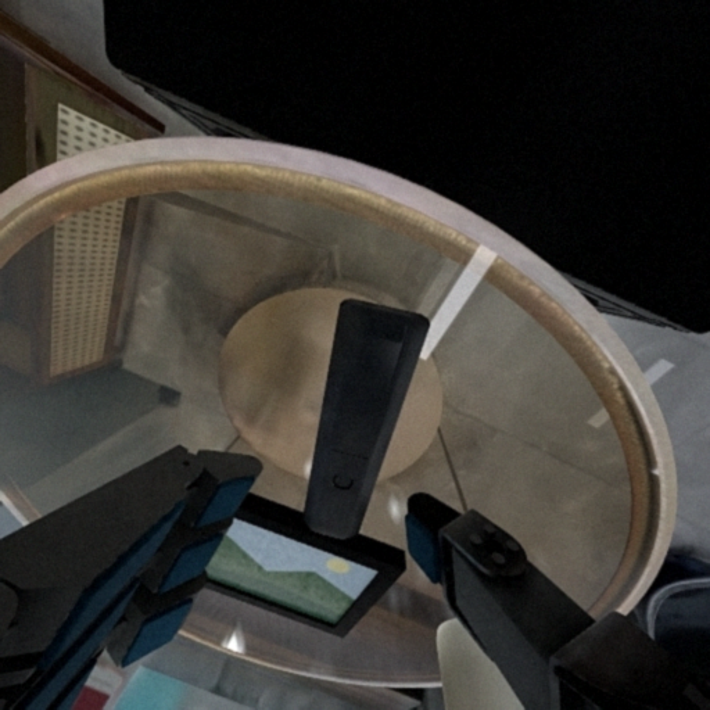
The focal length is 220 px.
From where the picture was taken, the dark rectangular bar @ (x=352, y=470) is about 13 centimetres away.
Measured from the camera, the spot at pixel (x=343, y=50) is 15 centimetres away.
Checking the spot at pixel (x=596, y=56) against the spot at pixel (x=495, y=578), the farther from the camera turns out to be the spot at pixel (x=596, y=56).
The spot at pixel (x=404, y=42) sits 14 centimetres from the camera.
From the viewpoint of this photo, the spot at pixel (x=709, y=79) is 13 centimetres away.
